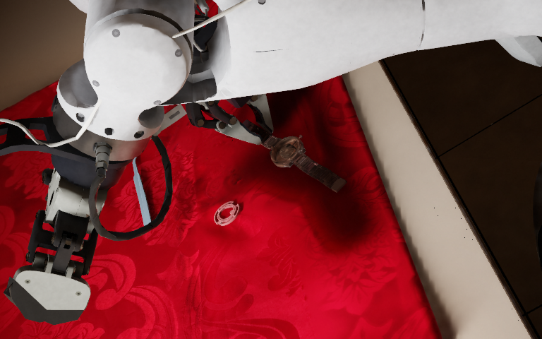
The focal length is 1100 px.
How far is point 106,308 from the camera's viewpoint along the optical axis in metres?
1.155

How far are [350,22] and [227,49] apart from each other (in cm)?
9.1

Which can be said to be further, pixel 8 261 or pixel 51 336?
pixel 8 261

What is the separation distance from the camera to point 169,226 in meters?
1.190

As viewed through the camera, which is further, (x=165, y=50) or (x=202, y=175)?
(x=202, y=175)

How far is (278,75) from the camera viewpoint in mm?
777

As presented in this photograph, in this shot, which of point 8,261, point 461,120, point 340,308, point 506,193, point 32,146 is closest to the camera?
point 32,146

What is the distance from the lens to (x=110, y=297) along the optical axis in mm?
1164

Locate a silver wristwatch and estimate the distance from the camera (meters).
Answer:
(300,162), 1.130 meters

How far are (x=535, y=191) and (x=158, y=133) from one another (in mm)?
848

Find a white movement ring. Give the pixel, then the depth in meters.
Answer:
(226, 219), 1.137 meters

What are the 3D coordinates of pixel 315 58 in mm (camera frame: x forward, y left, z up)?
(773, -31, 77)

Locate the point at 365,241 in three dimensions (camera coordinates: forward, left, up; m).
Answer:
(1.017, -0.087, -0.067)

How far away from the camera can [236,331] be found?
3.374 ft

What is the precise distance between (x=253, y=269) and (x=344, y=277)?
11.1cm

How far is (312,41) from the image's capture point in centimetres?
76.2

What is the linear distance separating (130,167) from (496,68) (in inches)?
46.81

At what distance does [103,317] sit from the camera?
1.148 metres

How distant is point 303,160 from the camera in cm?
113.0
